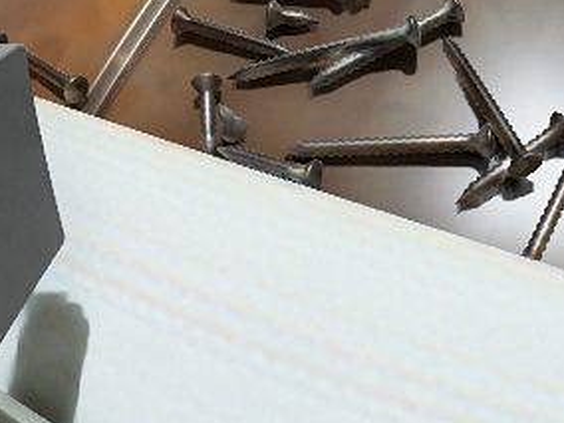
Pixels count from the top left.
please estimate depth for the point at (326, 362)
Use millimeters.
83 millimeters.
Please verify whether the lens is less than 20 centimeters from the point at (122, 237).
Yes.
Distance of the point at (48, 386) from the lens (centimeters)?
9.1 centimeters.
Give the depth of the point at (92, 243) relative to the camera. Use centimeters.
9.8 centimeters.
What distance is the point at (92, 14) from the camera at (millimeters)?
141 millimeters.
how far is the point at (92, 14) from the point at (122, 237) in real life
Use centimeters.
6.9 centimeters.
